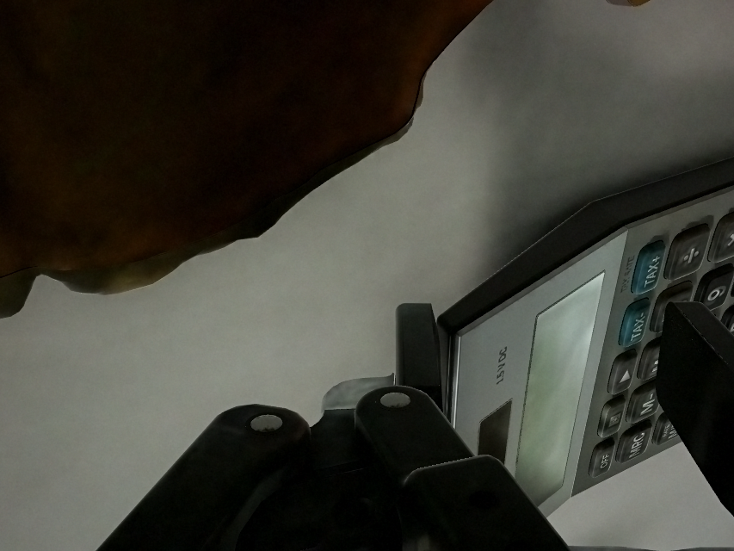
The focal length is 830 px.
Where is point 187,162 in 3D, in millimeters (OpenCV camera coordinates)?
(-20, -13, 94)

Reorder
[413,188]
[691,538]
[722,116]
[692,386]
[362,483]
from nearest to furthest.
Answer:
[362,483]
[692,386]
[413,188]
[722,116]
[691,538]

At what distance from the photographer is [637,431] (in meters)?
0.242

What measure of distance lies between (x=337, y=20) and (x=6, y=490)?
0.432ft

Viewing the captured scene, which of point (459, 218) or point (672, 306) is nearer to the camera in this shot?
point (672, 306)

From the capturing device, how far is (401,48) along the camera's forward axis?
0.096 meters

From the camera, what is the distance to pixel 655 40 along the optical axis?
0.578 ft

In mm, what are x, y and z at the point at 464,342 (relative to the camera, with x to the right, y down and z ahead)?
(19, 13, 163)

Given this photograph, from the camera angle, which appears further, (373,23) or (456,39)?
(456,39)

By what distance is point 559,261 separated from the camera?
177 millimetres

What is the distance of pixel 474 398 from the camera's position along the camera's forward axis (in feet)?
0.582

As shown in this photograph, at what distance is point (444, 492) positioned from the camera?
0.303ft

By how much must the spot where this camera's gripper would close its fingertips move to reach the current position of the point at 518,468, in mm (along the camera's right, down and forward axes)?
(3, 36, 45)

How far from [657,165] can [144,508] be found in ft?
0.499

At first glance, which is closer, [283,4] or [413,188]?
[283,4]

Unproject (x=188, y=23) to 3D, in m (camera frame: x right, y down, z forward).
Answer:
(-0.020, -0.027, 0.091)

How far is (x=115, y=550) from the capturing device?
0.091m

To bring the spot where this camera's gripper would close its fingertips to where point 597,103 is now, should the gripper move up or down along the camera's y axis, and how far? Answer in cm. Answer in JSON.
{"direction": "up", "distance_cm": 5.0}

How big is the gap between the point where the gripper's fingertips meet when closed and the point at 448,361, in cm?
1.9

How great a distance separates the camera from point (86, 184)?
0.088m

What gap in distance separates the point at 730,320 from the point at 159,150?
0.612 feet

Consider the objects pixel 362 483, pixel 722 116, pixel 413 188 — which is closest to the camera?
pixel 362 483

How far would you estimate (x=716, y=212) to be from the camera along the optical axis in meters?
0.198

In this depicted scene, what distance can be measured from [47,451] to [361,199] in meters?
0.084

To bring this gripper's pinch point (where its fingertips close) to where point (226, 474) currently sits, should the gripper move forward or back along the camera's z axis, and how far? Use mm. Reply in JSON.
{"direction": "back", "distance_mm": 64}

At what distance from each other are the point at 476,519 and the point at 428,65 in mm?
51
